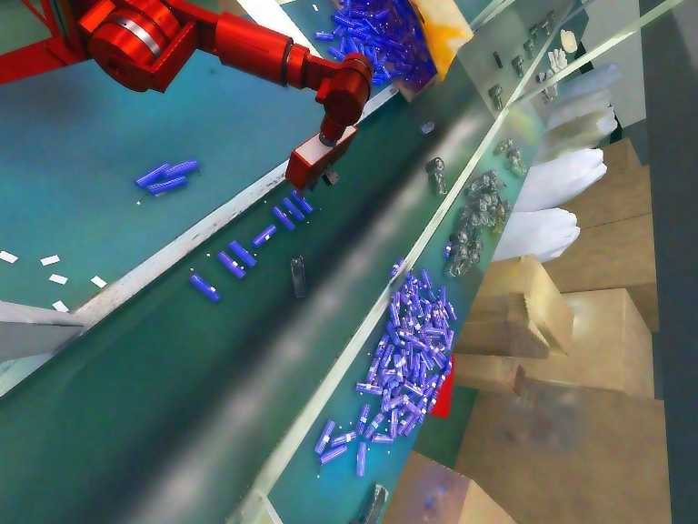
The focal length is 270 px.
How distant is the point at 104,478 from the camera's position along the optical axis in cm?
43.1

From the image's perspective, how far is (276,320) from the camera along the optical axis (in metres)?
0.63

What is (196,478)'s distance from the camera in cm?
49.3

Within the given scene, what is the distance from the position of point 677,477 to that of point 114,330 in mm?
729

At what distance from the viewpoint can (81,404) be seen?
1.423 feet

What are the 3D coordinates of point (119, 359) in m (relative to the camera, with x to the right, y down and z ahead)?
(-0.391, 0.167, 0.469)

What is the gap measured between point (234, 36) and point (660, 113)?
2.978 feet

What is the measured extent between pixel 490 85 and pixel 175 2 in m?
1.68

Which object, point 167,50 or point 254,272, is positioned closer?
point 167,50

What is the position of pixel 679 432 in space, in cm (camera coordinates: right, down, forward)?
(30.8, 15.9, 25.6)

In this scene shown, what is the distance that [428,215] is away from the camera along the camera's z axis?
1.00m

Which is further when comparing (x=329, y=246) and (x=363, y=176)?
(x=363, y=176)

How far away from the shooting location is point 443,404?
119.5 centimetres

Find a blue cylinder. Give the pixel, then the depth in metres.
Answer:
(148,180), 0.504 metres

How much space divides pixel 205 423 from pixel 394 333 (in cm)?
47.0

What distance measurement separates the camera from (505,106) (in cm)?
157.6

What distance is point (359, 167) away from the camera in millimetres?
863

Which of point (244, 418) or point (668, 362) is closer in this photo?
point (668, 362)
